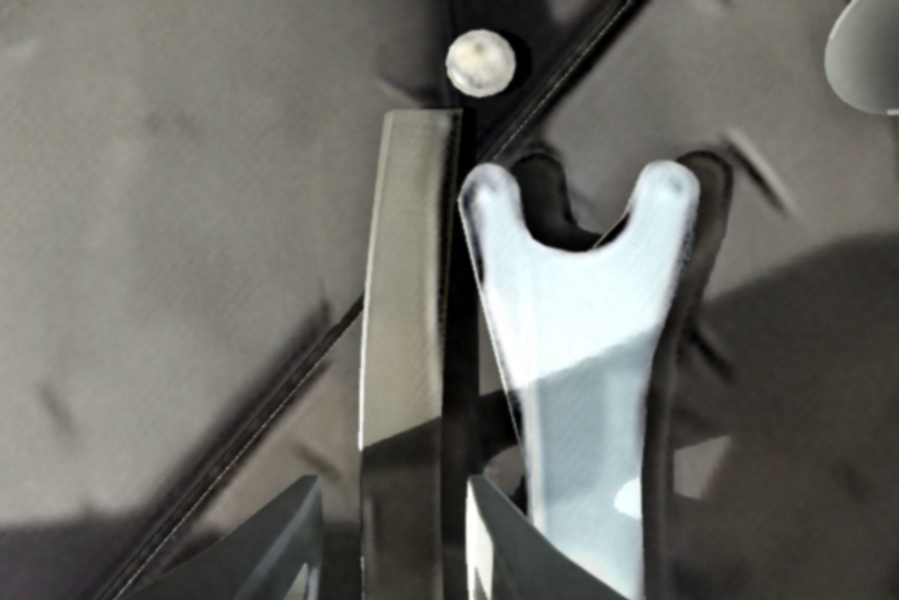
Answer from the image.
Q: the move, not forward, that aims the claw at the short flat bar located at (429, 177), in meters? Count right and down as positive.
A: 0.006, -0.051
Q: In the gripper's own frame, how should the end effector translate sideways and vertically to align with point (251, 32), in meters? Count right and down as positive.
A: -0.029, -0.076
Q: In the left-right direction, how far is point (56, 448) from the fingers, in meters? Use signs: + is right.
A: -0.064
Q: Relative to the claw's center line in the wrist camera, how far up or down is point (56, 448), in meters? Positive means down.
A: -0.003
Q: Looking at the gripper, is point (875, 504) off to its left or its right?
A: right
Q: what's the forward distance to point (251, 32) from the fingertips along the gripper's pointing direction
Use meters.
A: 0.047
